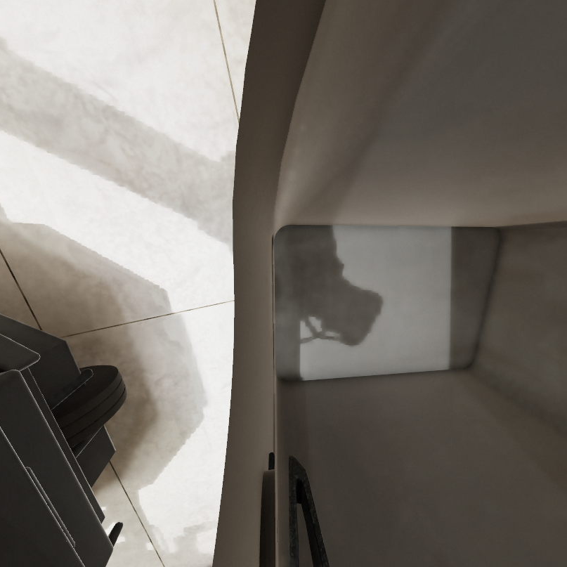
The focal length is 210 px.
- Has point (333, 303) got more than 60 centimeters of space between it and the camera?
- No
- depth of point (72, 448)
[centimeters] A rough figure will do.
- Approximately 23 centimeters
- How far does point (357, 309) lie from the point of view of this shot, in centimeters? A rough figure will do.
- Approximately 30 centimeters
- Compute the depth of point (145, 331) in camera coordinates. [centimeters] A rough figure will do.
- Approximately 33 centimeters
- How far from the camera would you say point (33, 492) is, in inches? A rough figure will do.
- Approximately 5 inches
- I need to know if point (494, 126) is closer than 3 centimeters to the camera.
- No
